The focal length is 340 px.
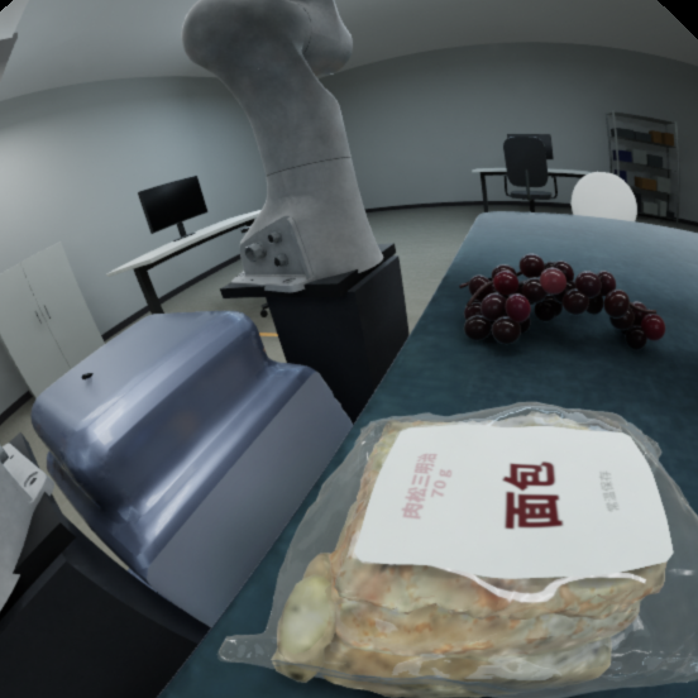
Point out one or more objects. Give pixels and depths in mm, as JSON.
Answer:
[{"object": "bread bag", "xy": [593, 532], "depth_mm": 54}, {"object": "dark red grapes", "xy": [646, 323], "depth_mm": 174}]

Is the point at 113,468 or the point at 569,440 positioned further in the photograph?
the point at 113,468

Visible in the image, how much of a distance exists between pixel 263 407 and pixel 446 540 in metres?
0.26

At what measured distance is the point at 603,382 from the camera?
17.0cm

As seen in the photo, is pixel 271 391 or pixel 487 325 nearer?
pixel 487 325

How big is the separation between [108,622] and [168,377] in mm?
194

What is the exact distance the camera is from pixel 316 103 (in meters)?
0.31

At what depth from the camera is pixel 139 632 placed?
0.15 meters

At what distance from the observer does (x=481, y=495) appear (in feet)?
0.23

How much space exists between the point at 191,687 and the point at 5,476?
17.5 centimetres

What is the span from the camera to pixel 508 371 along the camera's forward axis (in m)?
0.20

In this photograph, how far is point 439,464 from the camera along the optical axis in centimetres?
8.1

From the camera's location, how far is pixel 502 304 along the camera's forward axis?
0.704 ft

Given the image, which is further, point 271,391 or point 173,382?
point 271,391

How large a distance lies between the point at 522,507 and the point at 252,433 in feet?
0.82

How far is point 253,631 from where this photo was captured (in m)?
0.09

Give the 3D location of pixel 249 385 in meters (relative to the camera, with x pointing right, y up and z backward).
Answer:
(-0.094, -0.034, -0.312)

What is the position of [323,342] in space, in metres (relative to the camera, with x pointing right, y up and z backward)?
(-0.034, 0.009, -0.443)
